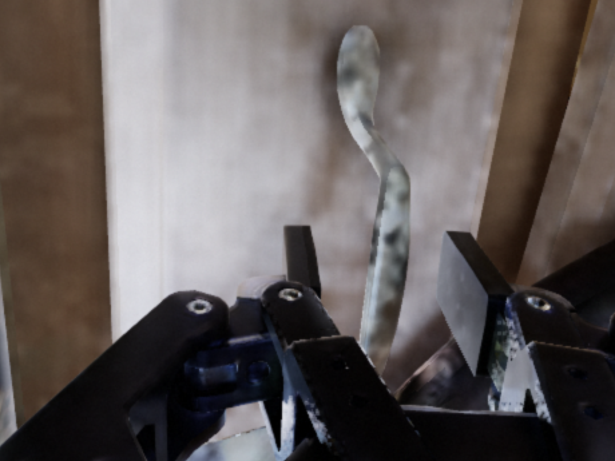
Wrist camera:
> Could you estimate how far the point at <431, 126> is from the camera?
19.1 cm
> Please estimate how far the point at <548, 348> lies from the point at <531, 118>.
15.3 cm
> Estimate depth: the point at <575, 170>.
23.0 cm
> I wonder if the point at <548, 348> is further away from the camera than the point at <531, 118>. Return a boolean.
False
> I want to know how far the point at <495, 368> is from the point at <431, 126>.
8.2 cm
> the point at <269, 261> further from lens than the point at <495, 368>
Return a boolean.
True
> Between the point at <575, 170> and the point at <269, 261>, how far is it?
12.4 cm
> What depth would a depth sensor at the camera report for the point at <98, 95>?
15.6 cm
